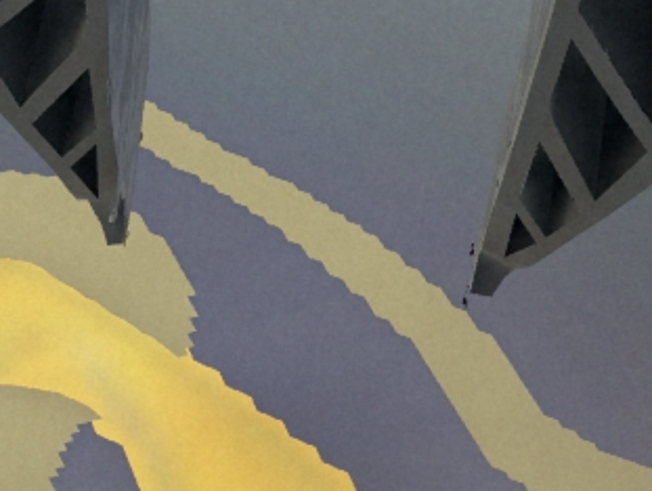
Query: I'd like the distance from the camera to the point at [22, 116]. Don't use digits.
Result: Fourteen inches
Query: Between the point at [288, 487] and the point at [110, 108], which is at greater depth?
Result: The point at [288, 487]
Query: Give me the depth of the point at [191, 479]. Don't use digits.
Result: Nineteen inches
